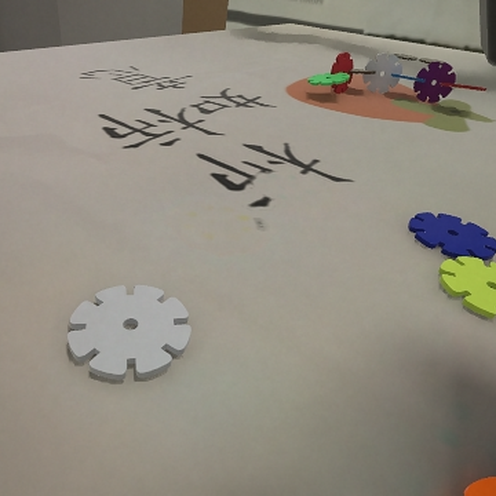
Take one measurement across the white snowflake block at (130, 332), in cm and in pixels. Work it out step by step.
Real size ≈ 3.2 cm
Endpoints: (68, 332), (191, 332)
Size in the image = 191 - 68 = 123 px
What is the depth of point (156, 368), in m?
0.10
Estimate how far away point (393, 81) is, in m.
0.36
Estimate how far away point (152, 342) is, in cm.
10.5
